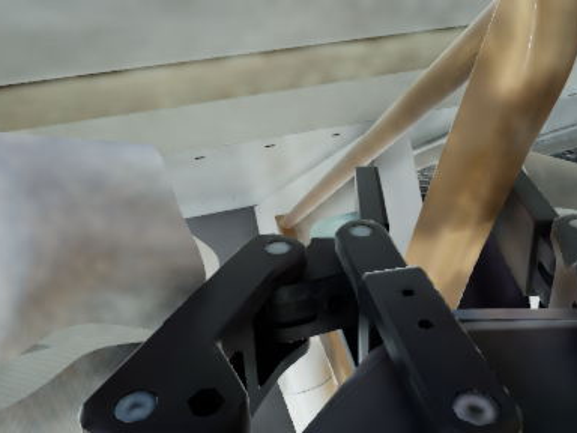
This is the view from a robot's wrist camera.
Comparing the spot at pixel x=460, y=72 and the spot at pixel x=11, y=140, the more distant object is the spot at pixel x=460, y=72.
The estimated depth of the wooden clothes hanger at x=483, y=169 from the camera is 13.8 cm.
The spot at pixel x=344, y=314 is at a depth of 12.8 cm.
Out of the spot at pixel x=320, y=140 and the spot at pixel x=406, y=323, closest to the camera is the spot at pixel x=406, y=323.
